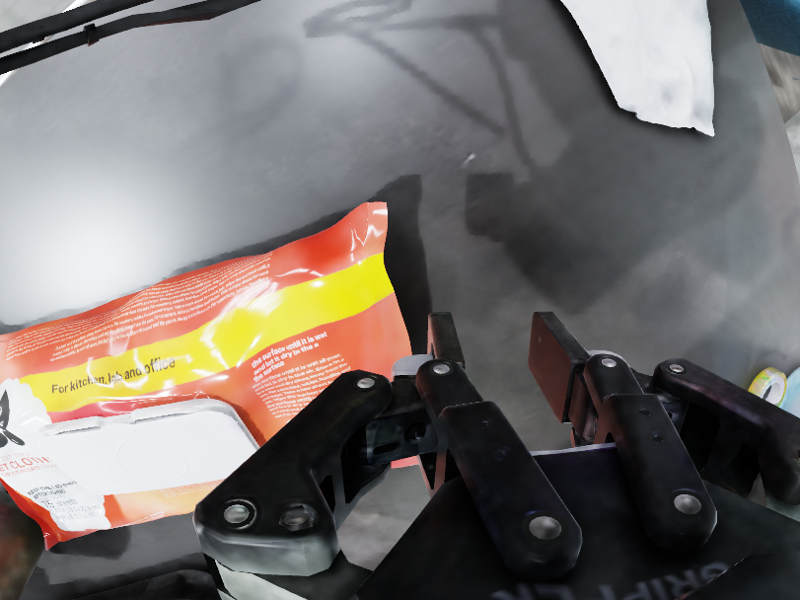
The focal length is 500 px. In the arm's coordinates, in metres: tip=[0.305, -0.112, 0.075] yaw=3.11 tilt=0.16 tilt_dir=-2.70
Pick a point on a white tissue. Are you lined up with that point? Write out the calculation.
White tissue: pixel (635, 30)
Going straight down, the gripper lands at: (422, 264)
Gap right in the image ≈ 0.130 m
Gap up in the image ≈ 0.141 m
Image right, in the arm's axes = (cos(yaw), sin(yaw)) = (cos(3.11), sin(3.11)) = (-1.000, 0.032)
Image up, in the arm's axes = (-sin(yaw), cos(yaw)) = (-0.032, -1.000)
Move = gap right · image right + gap up · image up = 0.130 · (-1.000, 0.032) + 0.141 · (-0.032, -1.000) = (-0.135, -0.137) m
Goal = tip + move = (0.305, -0.112) + (-0.135, -0.137) = (0.170, -0.249) m
Length of the move = √((-0.135)² + (-0.137)²) = 0.192 m
Lined up (within 0.02 m)? 0.192 ≥ 0.02, so no
